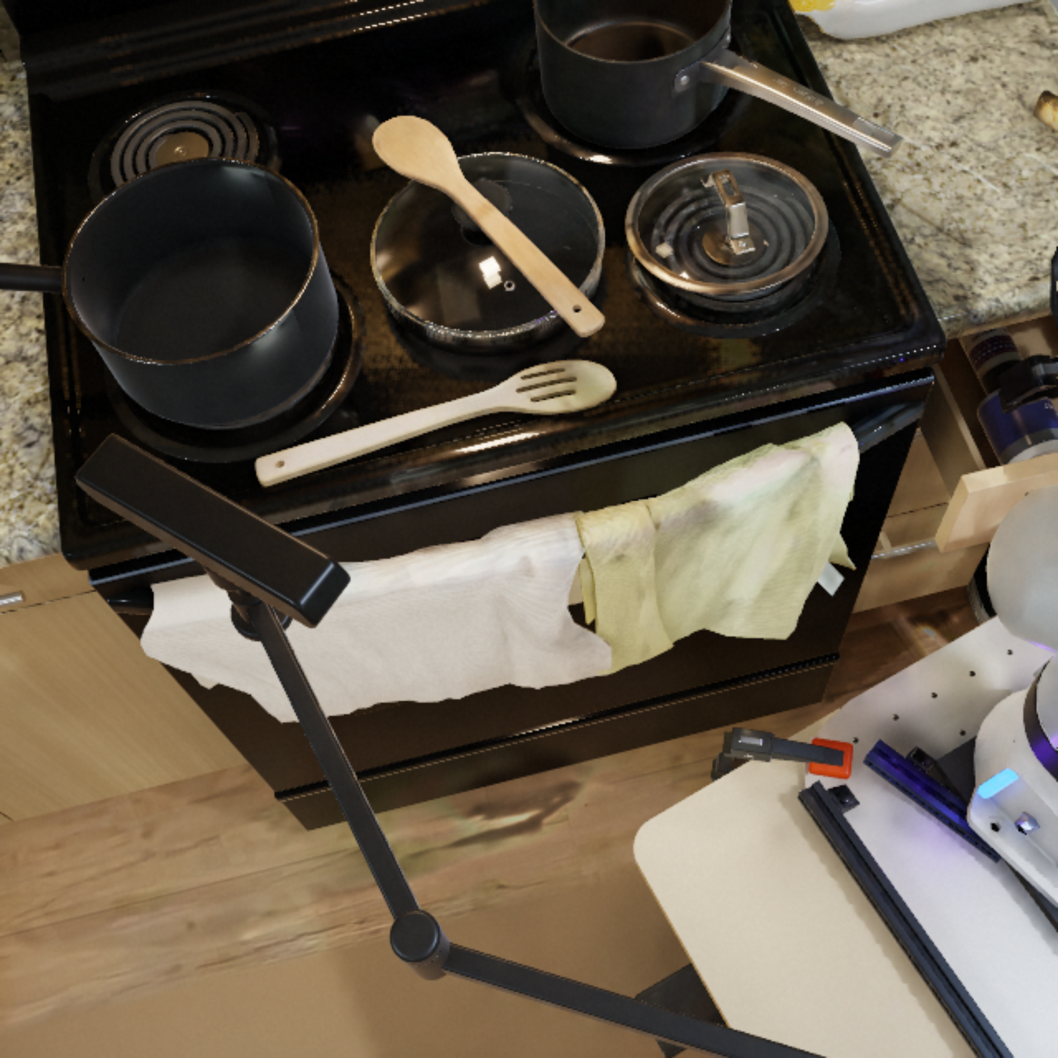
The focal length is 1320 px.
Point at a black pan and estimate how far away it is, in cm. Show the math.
Location: (181, 308)
Opposite edges: (116, 186), (264, 413)
Span in pixels = √((264 - 116)² + (413 - 186)²) = 271 px
Actual span ≈ 22.9 cm
Distance = focal length × actual span / span in pixels = 1320 × 22.9 / 271 = 111.5 cm
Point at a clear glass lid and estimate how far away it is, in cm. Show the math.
Location: (774, 215)
Opposite edges: (624, 223), (828, 223)
Span in pixels = 828 - 624 = 204 px
Actual span ≈ 17.8 cm
Distance = focal length × actual span / span in pixels = 1320 × 17.8 / 204 = 115.2 cm
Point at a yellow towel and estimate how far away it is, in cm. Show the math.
Location: (723, 566)
Opposite edges: (583, 598), (841, 522)
Span in pixels = √((841 - 583)² + (598 - 522)²) = 269 px
Actual span ≈ 25.5 cm
Distance = focal length × actual span / span in pixels = 1320 × 25.5 / 269 = 125.1 cm
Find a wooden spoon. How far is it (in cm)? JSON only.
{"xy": [433, 157], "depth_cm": 113.3}
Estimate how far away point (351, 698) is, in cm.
132.8
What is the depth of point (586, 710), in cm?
166.8
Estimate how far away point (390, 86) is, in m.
1.300
